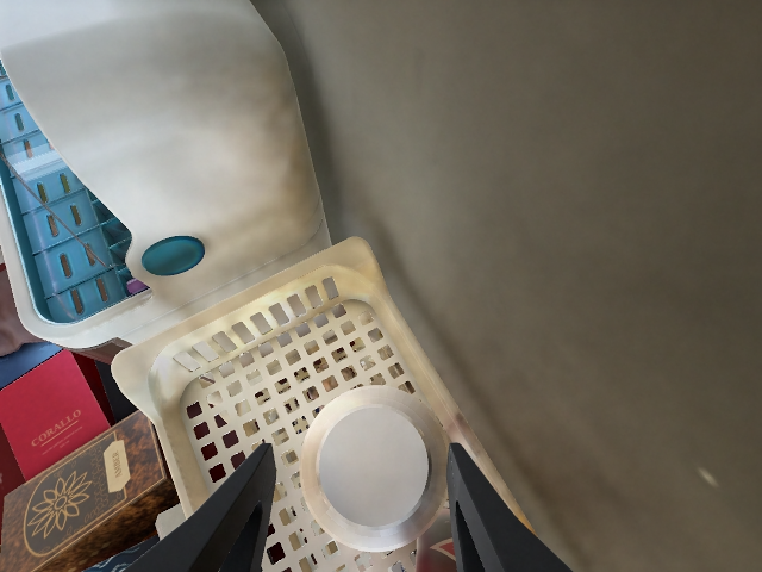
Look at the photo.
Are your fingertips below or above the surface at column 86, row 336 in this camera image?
Below
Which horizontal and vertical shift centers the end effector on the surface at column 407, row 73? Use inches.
0.6 inches right and 4.0 inches up
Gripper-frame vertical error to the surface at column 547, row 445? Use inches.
2.0 inches down
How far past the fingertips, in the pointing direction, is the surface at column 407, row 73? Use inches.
About 3.1 inches
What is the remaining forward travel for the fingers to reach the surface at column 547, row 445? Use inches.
About 2.0 inches
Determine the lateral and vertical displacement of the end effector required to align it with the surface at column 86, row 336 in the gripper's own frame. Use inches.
8.4 inches left and 2.8 inches down
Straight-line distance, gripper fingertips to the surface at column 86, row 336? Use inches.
About 11.1 inches
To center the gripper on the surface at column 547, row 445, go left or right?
Right
